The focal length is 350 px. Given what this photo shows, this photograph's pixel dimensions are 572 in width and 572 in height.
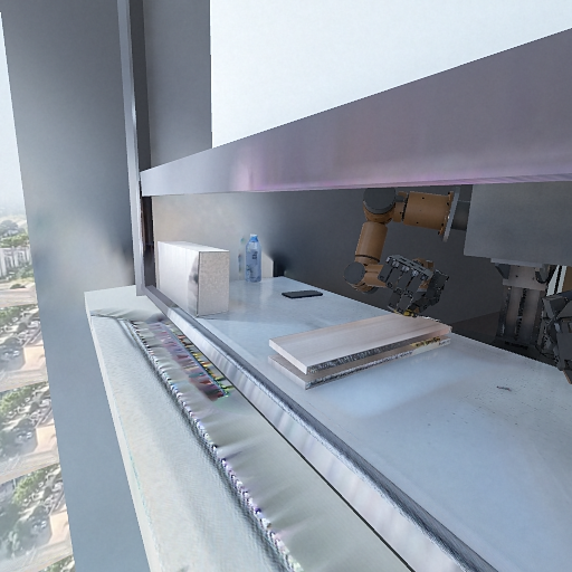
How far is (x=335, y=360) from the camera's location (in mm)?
798

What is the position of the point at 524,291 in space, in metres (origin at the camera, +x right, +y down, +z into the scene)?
(0.941, 0.020, 1.379)

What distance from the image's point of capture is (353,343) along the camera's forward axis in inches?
35.07

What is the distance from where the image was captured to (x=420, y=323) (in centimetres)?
106.6

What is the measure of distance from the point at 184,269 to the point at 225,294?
169 millimetres

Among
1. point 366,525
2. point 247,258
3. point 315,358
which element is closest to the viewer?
point 366,525

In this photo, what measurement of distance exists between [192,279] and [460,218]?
1005 mm

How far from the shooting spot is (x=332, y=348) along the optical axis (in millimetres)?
857

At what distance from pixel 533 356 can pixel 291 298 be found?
978 millimetres

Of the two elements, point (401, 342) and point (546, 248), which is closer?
point (401, 342)

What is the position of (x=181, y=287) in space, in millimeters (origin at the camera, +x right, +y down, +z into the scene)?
(-389, 6, 1302)

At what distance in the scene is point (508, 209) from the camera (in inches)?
45.83

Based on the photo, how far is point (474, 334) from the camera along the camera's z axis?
163.4 centimetres

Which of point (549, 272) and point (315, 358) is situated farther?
point (549, 272)

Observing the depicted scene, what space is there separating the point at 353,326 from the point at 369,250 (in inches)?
20.37

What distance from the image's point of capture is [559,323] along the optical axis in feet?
1.84

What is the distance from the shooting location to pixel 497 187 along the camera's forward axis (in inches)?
46.36
